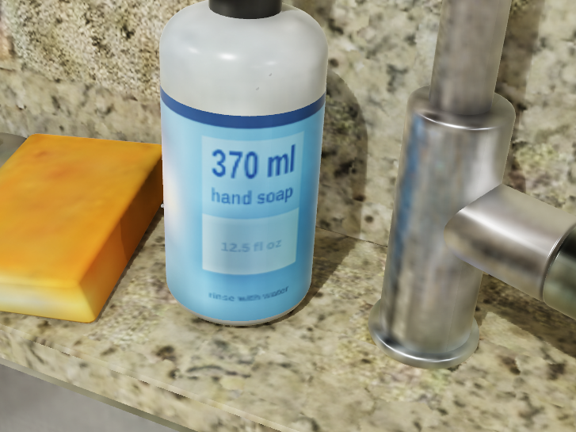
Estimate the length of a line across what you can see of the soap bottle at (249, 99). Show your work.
True size ≈ 6.2 cm
Endpoints: (160, 99), (325, 99)
Apparent size = 325 − 160 = 165 px
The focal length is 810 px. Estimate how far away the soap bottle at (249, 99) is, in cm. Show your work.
Distance from the camera = focal length × true size / apparent size = 810 × 6.2 / 165 = 30.4 cm
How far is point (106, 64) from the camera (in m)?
0.412
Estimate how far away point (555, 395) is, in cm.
31.3
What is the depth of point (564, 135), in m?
0.333
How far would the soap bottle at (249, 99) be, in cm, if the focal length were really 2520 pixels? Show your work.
Distance from the camera = focal length × true size / apparent size = 2520 × 6.2 / 165 = 94.7 cm
